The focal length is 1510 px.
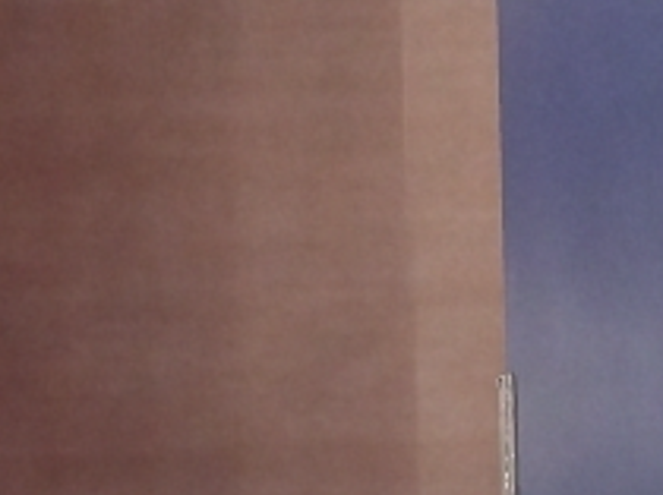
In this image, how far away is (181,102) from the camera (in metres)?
0.74

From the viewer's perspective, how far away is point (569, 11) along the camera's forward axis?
0.29 metres

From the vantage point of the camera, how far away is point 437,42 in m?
0.75

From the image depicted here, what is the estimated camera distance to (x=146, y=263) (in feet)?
2.38

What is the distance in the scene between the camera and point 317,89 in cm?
74.1

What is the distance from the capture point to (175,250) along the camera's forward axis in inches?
28.60

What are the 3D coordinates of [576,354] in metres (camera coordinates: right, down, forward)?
(0.046, 0.020, 0.288)

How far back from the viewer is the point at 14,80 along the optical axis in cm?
73.1

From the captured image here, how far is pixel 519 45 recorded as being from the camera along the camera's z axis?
1.095 feet

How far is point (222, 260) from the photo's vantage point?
2.387 ft
